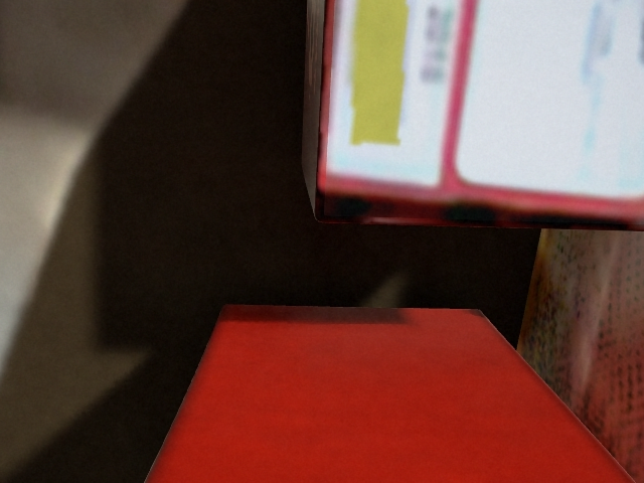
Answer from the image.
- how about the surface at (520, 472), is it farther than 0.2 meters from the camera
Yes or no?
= no
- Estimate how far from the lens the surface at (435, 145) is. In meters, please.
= 0.101
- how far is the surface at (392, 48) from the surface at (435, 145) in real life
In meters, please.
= 0.014
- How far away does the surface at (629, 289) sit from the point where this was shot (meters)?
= 0.145
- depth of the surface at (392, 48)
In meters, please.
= 0.099
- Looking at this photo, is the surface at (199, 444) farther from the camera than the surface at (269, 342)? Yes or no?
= no
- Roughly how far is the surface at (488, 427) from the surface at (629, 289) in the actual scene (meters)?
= 0.057
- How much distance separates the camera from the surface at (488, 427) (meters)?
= 0.105
